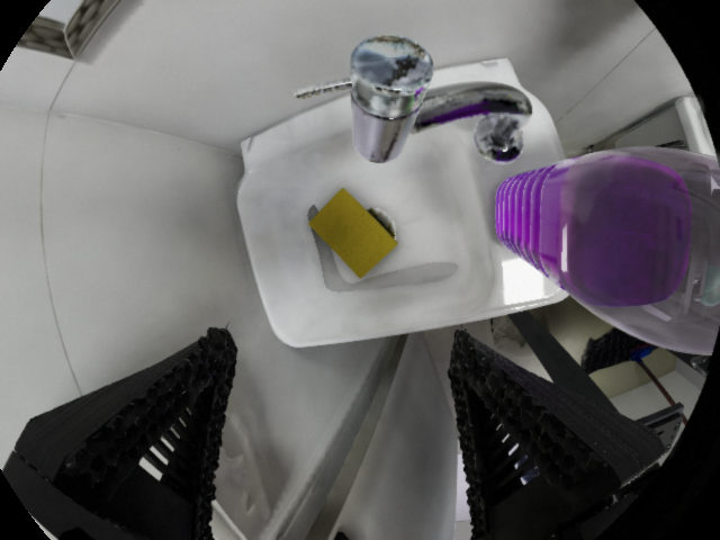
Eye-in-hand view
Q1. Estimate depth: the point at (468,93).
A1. 12 centimeters

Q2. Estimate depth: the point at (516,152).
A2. 25 centimeters

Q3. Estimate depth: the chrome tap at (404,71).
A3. 8 centimeters

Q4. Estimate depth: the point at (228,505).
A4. 15 centimeters

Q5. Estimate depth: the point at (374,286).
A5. 41 centimeters

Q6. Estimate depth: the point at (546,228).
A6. 13 centimeters

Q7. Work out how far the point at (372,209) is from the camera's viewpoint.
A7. 41 centimeters

